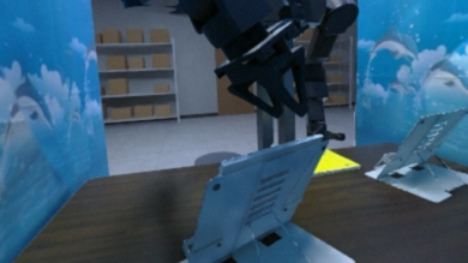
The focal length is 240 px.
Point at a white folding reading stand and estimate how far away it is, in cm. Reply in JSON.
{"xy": [438, 185], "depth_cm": 55.2}
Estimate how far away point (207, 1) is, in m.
0.252
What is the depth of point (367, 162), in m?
0.705
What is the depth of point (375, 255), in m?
0.359
